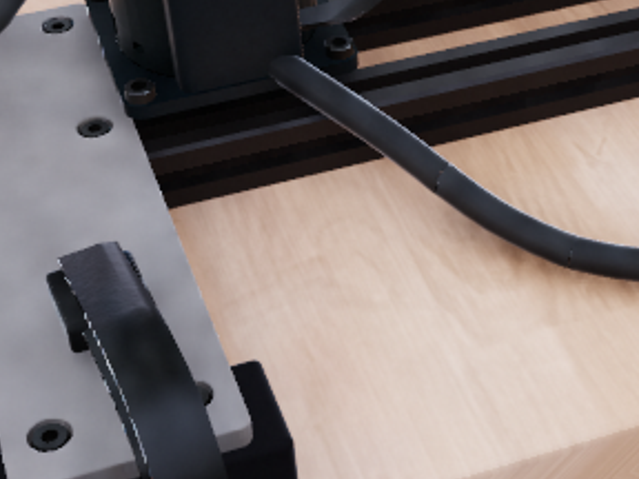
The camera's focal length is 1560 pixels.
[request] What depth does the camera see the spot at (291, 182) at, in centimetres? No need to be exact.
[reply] 44 cm
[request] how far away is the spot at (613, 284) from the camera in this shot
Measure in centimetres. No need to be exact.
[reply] 39 cm
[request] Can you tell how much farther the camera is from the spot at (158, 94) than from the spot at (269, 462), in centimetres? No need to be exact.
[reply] 8 cm
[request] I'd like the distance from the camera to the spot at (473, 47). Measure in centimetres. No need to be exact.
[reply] 45 cm
